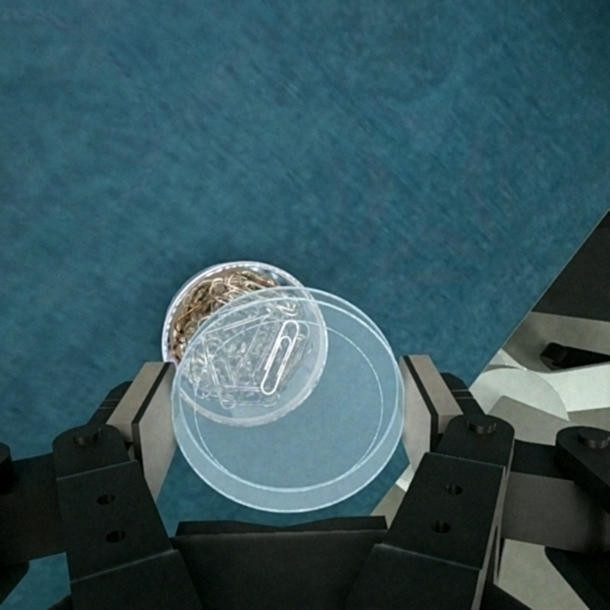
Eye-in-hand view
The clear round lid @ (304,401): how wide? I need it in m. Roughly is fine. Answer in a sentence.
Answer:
A gripper closing on the clear round lid @ (304,401) needs an opening of about 0.06m.
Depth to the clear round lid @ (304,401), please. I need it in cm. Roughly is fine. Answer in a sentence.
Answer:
The clear round lid @ (304,401) has a depth from the camera of 15cm.
